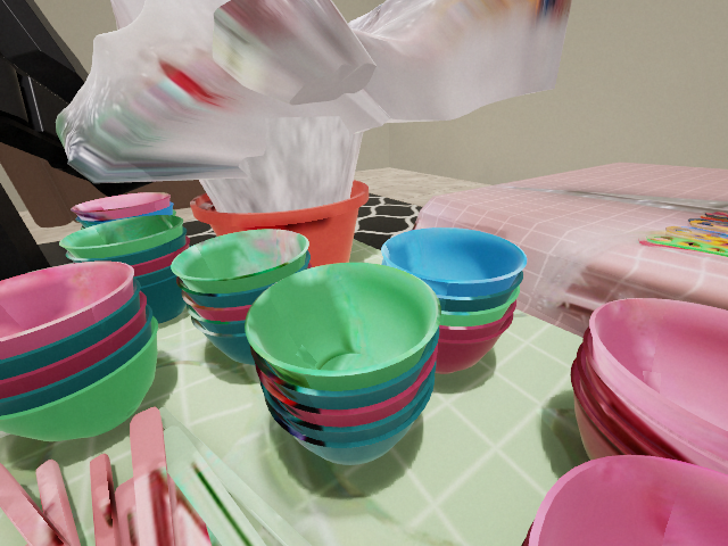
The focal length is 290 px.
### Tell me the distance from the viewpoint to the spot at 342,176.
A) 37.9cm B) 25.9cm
B) 25.9cm

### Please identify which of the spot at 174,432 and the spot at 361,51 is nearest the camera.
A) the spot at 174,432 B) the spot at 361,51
A) the spot at 174,432

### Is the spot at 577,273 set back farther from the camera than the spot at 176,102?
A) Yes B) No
A) Yes

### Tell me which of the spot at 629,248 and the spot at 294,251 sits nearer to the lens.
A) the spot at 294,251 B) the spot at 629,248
A) the spot at 294,251

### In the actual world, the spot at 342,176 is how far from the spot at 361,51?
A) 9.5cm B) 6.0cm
A) 9.5cm

